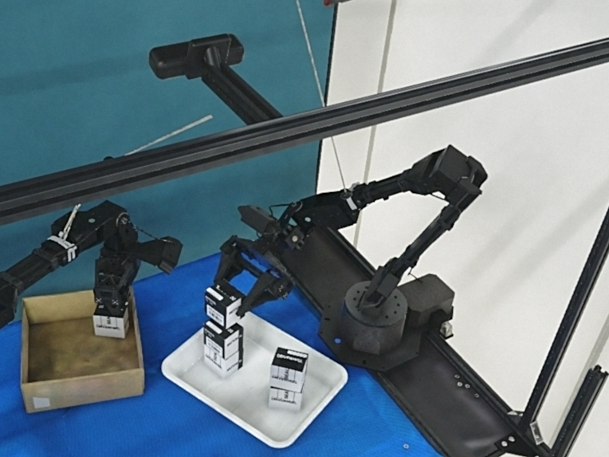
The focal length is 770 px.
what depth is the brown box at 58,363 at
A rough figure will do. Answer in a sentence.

I'd say 1.5 meters.

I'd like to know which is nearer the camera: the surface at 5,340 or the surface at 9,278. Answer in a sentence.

It looks like the surface at 9,278 is nearer.

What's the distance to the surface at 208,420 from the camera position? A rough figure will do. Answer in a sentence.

I'd say 1.4 meters.

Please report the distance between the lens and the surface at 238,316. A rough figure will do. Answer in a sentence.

It's roughly 1.4 meters from the lens.

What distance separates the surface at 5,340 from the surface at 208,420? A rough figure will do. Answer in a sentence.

I get 0.4 meters.

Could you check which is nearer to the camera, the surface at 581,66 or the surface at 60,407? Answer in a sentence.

The surface at 581,66 is the nearer one.

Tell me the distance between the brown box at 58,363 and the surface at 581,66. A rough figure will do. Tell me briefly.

About 1.1 meters apart.

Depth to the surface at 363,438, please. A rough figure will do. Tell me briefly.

Somewhere near 1.4 meters.

